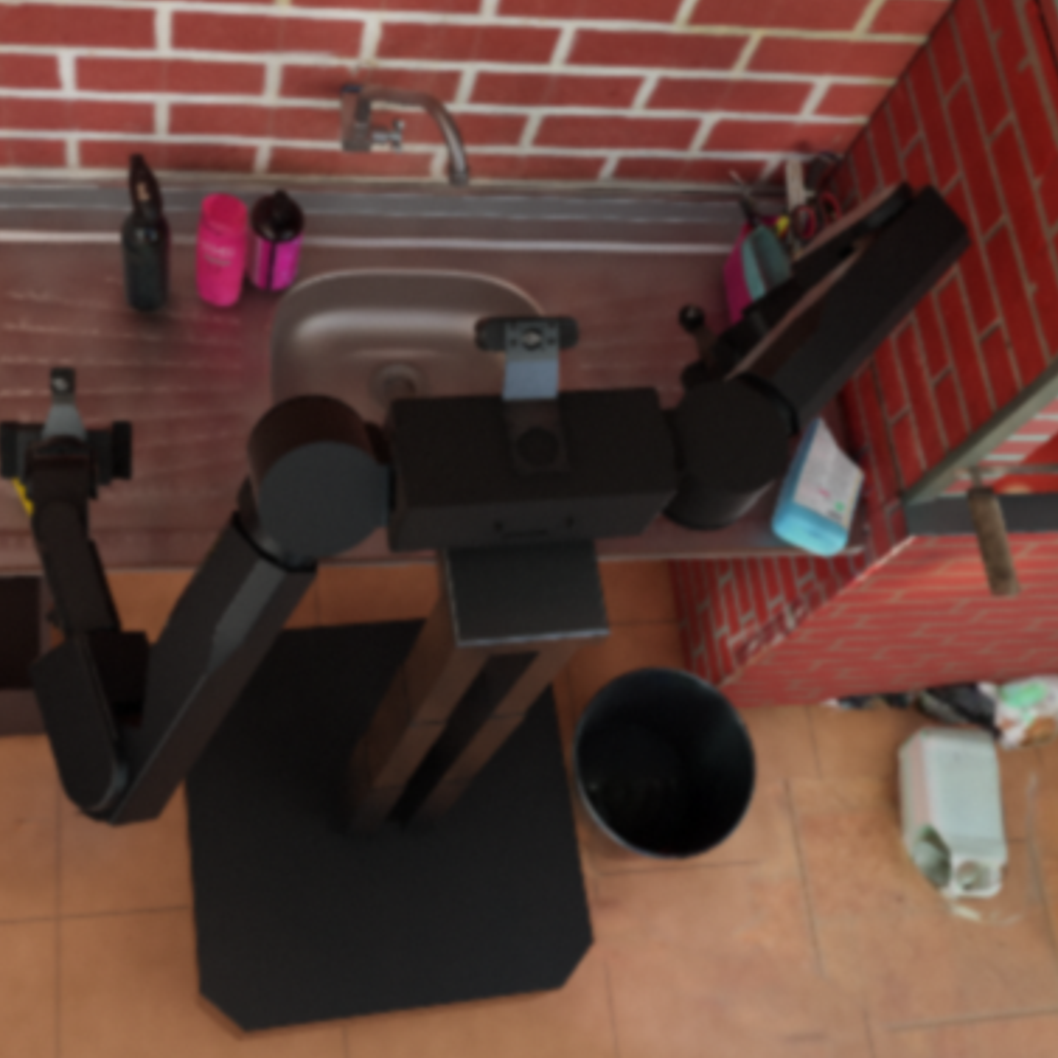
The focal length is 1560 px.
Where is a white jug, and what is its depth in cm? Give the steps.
Pixel: (944, 826)
Edges: (943, 724), (960, 900)
Apparent span = √((960 - 943)² + (900 - 724)²) = 177 px
True span ≈ 30.4 cm
Distance from the camera = focal length × true span / apparent span = 1560 × 30.4 / 177 = 267.9 cm
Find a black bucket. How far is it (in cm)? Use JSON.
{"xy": [630, 767], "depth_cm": 278.6}
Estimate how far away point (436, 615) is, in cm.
161.2
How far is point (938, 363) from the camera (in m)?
1.961
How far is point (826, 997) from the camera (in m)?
2.691
